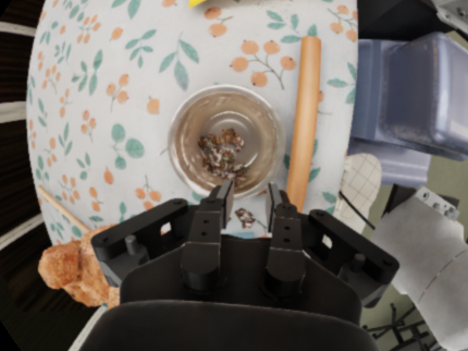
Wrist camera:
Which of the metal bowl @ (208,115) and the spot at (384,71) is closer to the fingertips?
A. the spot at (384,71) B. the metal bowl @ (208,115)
B.
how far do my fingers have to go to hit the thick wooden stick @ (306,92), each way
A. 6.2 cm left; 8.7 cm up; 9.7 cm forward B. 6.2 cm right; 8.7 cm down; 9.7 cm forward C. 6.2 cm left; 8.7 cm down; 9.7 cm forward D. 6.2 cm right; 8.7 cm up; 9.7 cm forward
D.
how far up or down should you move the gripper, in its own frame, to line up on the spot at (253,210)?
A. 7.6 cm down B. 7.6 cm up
A.
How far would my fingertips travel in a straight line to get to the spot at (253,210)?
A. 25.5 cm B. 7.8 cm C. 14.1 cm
C.
